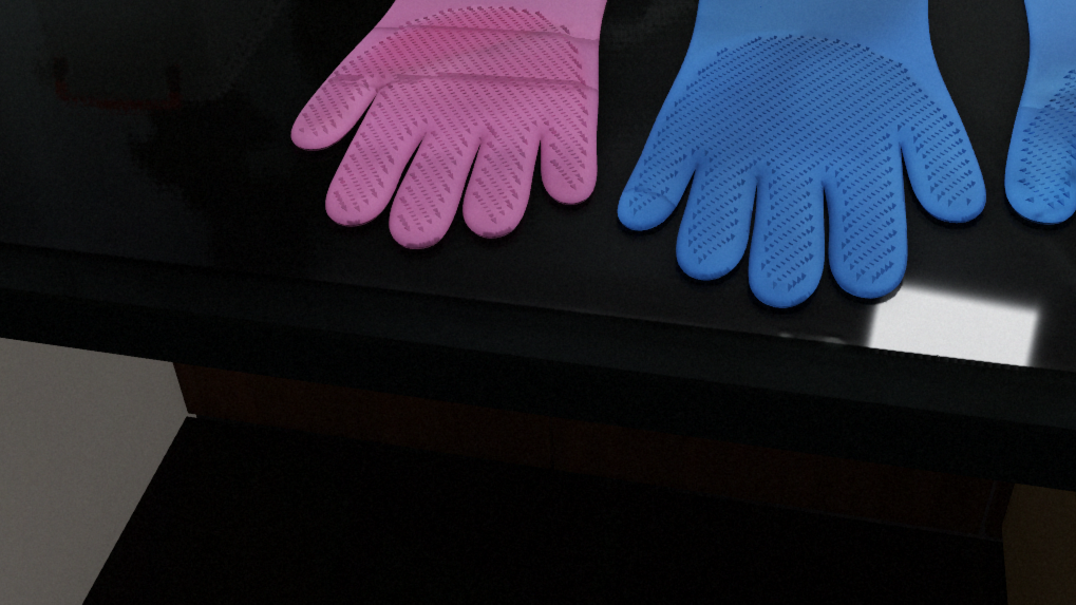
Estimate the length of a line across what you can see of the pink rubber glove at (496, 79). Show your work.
Real size ≈ 14.0 cm
Endpoints: (346, 56), (598, 95)
Size in pixels = √((598 − 346)² + (95 − 56)²) = 255 px
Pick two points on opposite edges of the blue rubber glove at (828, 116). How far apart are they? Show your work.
Real size ≈ 15.2 cm
Endpoints: (680, 68), (978, 165)
Size in pixels = √((978 − 680)² + (165 − 68)²) = 313 px
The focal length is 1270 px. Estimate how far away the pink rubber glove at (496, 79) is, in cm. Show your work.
Depth = focal length × real size / size in pixels = 1270 × 14.0 / 255 = 69.7 cm
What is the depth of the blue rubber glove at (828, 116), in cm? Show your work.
Depth = focal length × real size / size in pixels = 1270 × 15.2 / 313 = 61.7 cm
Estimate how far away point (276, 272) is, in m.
0.558
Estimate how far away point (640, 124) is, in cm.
62.4
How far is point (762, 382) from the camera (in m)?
0.486
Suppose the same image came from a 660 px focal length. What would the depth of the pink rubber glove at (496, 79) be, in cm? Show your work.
Depth = focal length × real size / size in pixels = 660 × 14.0 / 255 = 36.2 cm
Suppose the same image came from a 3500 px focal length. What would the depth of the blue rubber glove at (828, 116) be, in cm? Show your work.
Depth = focal length × real size / size in pixels = 3500 × 15.2 / 313 = 170.0 cm
